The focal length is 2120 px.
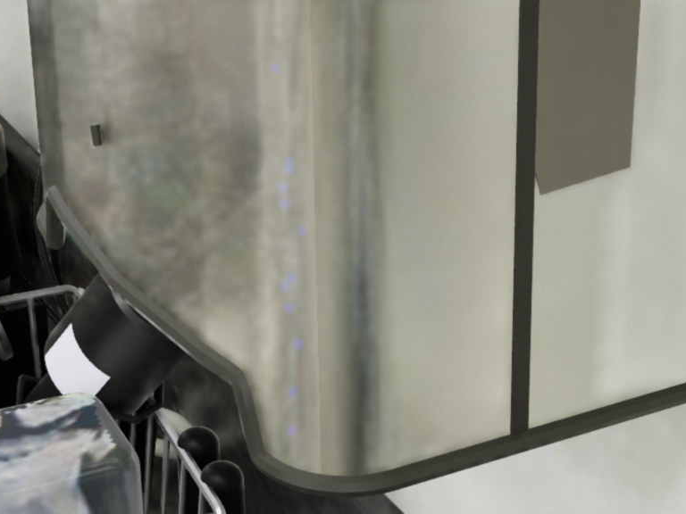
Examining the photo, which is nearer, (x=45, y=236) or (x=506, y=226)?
(x=506, y=226)

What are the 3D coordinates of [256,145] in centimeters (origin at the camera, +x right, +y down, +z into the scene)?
(-3.1, -4.0, 76.1)

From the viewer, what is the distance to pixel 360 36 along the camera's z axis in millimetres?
725

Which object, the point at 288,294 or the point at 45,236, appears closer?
the point at 288,294

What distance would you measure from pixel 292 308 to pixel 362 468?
70 millimetres

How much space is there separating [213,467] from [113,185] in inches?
10.62

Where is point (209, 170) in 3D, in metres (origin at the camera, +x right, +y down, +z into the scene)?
(-0.050, -0.032, 0.793)

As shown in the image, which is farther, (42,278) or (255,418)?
(42,278)

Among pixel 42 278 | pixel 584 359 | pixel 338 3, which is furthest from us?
pixel 42 278

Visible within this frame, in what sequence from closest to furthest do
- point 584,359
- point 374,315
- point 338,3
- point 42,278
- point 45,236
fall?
point 338,3, point 374,315, point 584,359, point 45,236, point 42,278

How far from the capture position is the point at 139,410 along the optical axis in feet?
4.164

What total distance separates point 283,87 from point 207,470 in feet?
1.323

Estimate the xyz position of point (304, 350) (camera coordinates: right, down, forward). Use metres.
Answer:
(-0.014, 0.034, 0.782)

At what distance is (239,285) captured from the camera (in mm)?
799

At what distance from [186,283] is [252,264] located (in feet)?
0.184

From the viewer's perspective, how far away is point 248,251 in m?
0.786

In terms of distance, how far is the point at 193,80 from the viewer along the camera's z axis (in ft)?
2.573

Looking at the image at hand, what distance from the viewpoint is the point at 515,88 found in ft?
2.503

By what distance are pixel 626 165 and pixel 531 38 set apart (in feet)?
0.242

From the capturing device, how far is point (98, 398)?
113.9 centimetres

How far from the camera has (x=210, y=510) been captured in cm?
110.4

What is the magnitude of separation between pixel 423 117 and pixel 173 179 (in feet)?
0.393

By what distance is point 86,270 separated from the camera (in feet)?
5.061
